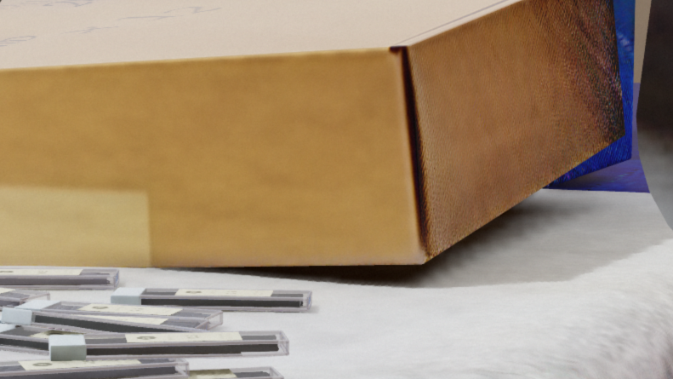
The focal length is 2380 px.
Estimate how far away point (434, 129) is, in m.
0.932
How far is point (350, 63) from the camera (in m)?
0.917
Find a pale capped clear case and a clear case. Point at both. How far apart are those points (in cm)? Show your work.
Pale capped clear case: at (168, 341), depth ≈ 73.5 cm
Clear case: at (76, 277), depth ≈ 92.6 cm
Difference across the image ≈ 5.7 cm
Depth difference = 92.6 - 73.5 = 19.1 cm
Straight-line distance = √(difference across the image² + depth difference²) = √(5.7² + 19.1²) = 19.9 cm
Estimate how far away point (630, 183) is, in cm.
155.8
